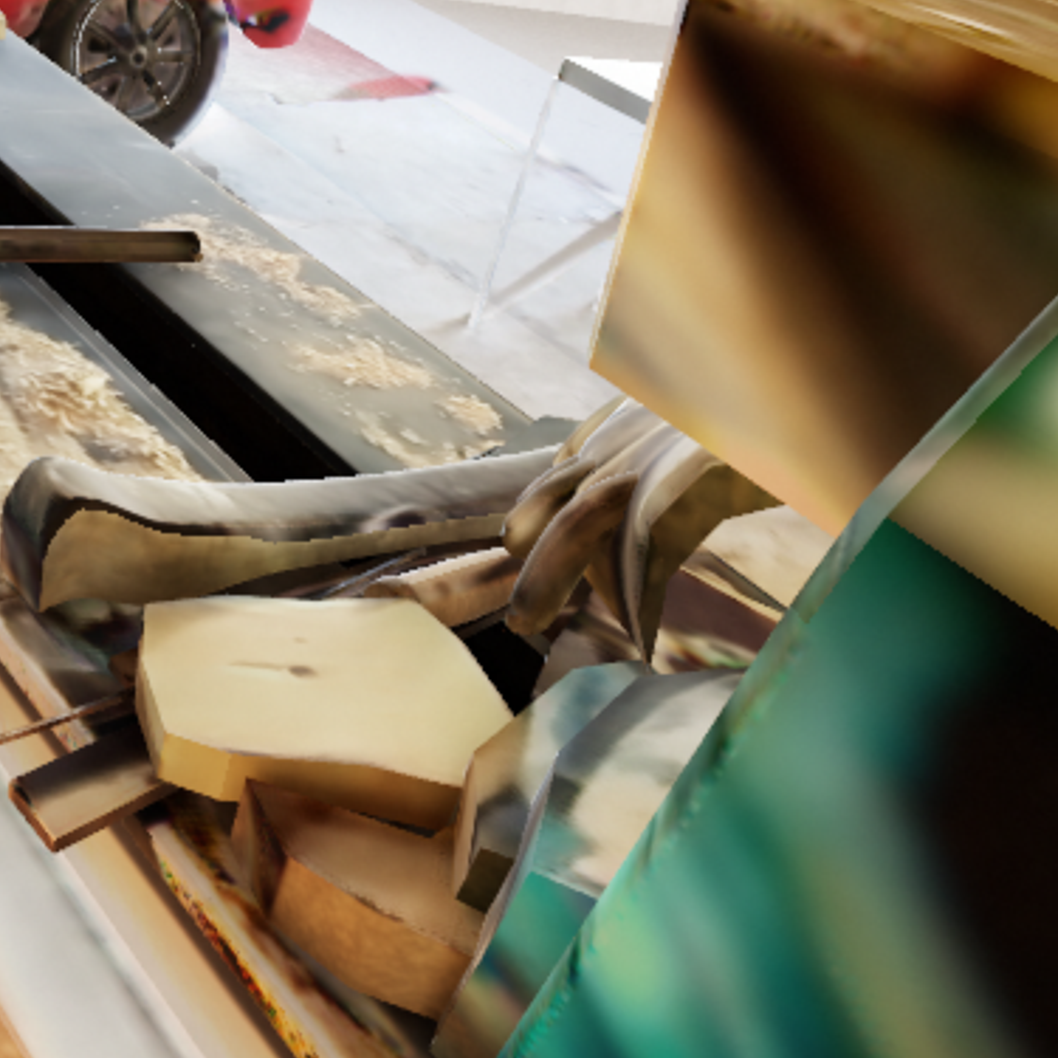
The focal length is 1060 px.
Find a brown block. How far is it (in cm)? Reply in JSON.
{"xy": [382, 949], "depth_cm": 29.8}
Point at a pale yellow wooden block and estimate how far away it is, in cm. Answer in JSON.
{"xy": [399, 726], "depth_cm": 34.5}
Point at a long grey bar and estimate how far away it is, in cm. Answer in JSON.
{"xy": [159, 529], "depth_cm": 39.3}
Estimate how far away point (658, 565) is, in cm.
35.9
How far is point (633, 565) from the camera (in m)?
0.368
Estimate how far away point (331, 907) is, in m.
0.301
